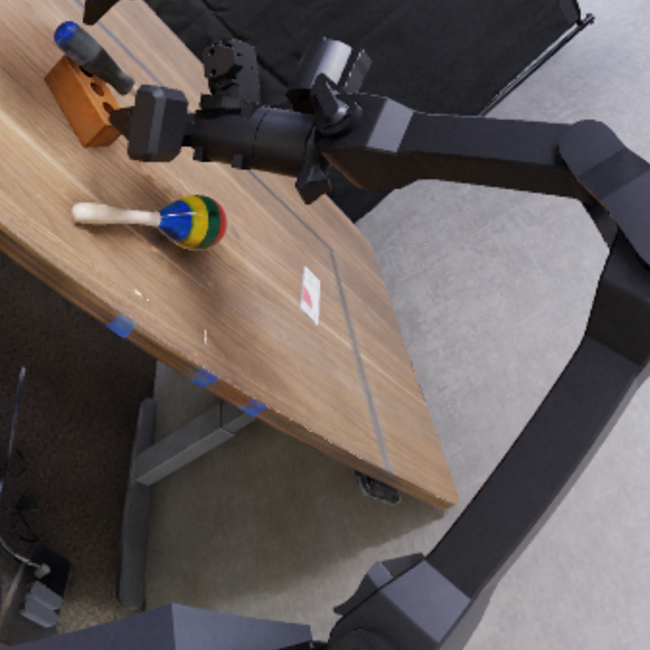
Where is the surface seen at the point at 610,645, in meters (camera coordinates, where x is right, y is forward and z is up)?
(0.363, 0.567, -0.451)

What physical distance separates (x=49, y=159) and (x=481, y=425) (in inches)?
30.14

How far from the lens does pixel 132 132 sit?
39.2 cm

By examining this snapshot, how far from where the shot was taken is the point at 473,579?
0.812ft

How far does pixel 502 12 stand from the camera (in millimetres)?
1103

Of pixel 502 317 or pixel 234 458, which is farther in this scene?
pixel 234 458

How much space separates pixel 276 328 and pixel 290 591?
58.8 cm

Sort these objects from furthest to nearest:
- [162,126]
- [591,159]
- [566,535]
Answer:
[566,535] > [162,126] > [591,159]

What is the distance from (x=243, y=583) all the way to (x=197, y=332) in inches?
29.31

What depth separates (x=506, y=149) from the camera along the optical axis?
307 millimetres

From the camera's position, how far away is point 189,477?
52.27 inches

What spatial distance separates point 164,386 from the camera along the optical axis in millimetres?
1642

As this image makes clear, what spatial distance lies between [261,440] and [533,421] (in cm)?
103.2

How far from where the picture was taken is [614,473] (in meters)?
0.693

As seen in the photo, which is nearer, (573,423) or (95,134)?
(573,423)

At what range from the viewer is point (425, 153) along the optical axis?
0.343 metres

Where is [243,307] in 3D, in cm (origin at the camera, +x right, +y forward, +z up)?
(-9.5, 62.3, 1.9)
